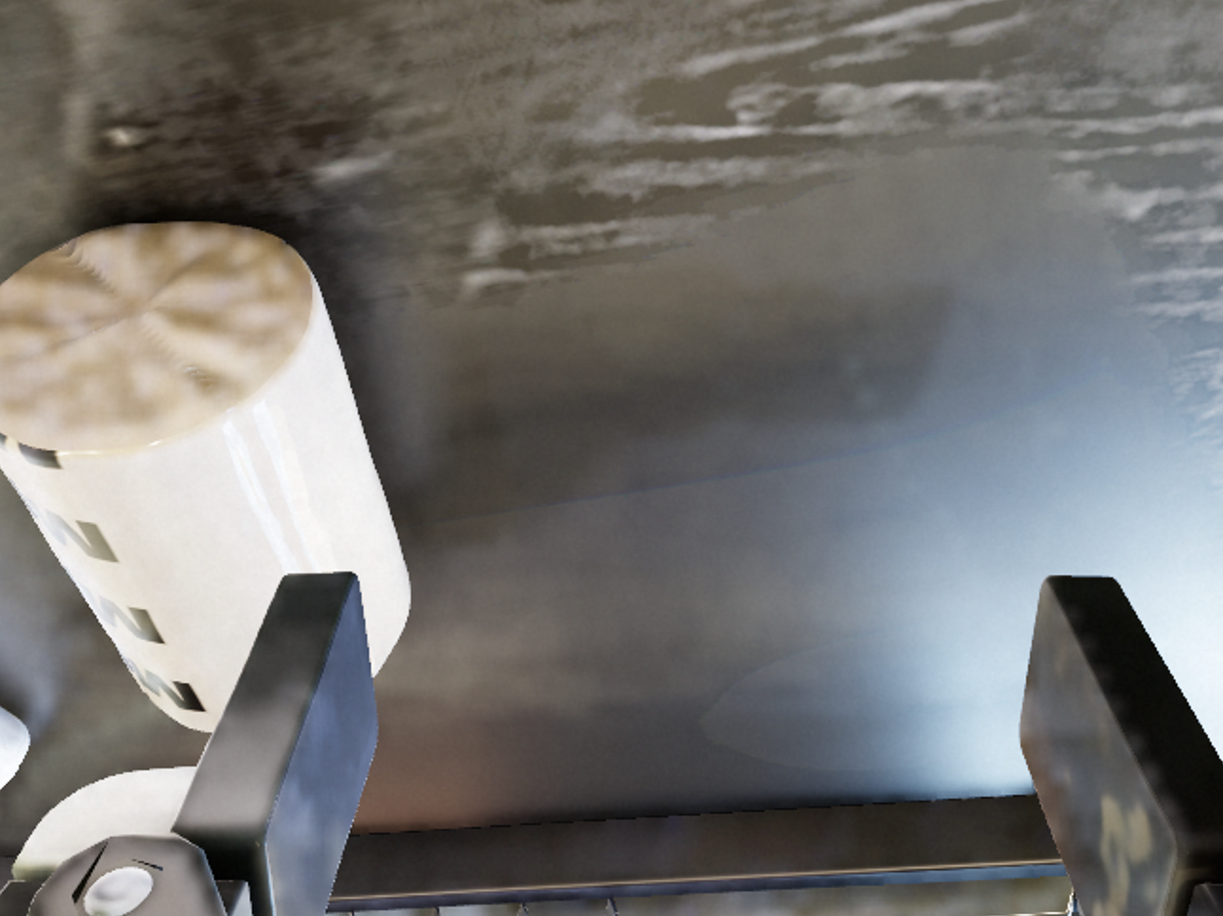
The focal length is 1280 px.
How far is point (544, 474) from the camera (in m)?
0.242
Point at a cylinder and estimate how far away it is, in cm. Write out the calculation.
Location: (169, 493)
Endpoints: (36, 521), (357, 411)
Size in the image = sqrt((357 - 36)**2 + (521 - 411)**2) = 339 px
Actual size ~ 4.7 cm
Depth = focal length * actual size / size in the image = 1280 * 4.7 / 339 = 17.7 cm
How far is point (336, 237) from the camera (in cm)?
20.0
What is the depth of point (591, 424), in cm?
23.2
